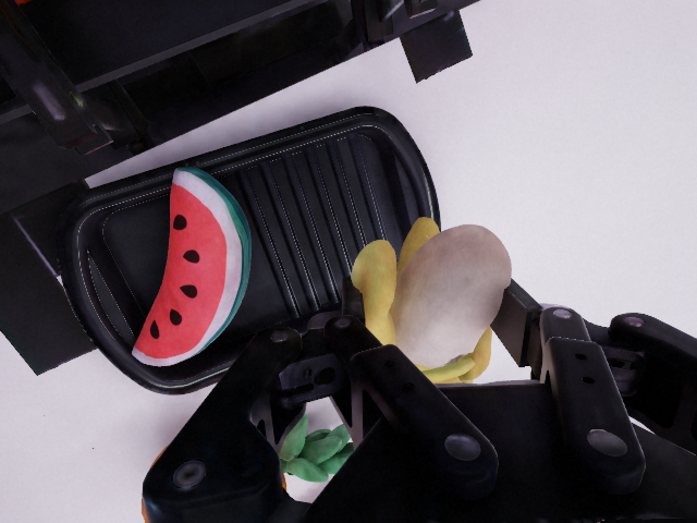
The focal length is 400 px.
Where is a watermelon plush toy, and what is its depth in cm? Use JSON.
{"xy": [211, 234], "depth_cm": 24.5}
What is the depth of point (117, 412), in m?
0.313
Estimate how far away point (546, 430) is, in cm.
8.3
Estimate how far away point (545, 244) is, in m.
0.368
